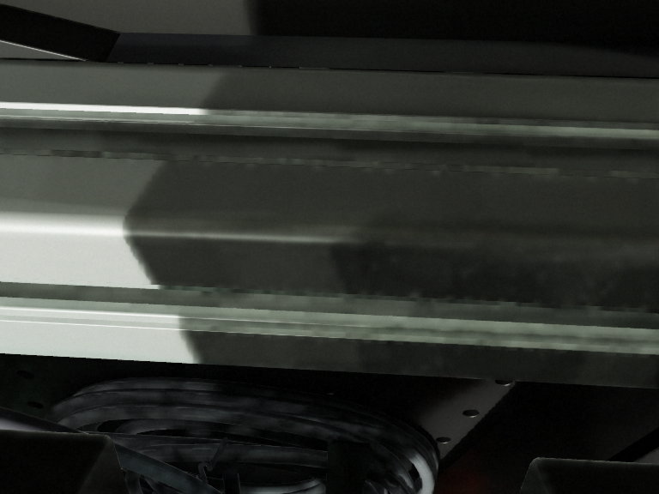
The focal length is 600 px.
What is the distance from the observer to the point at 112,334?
103 mm

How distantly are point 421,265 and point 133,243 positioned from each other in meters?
0.040

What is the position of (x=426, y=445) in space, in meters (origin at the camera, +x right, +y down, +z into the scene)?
(0.036, 0.073, 0.220)

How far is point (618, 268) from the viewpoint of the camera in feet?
0.264

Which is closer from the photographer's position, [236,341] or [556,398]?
[236,341]

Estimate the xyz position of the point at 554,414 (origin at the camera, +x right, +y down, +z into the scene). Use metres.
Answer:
(0.086, 0.064, 0.229)

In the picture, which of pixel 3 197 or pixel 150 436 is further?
pixel 150 436

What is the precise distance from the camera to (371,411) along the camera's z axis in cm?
20.6

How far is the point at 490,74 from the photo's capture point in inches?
4.06

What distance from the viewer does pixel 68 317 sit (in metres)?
0.101

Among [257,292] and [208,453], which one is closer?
[257,292]

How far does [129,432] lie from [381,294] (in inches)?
6.26

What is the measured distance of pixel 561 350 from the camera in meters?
0.097

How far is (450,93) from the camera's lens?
9.9 cm

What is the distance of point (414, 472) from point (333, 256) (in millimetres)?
202

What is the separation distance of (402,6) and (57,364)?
6.32 inches

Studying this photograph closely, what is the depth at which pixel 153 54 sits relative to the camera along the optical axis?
109 mm
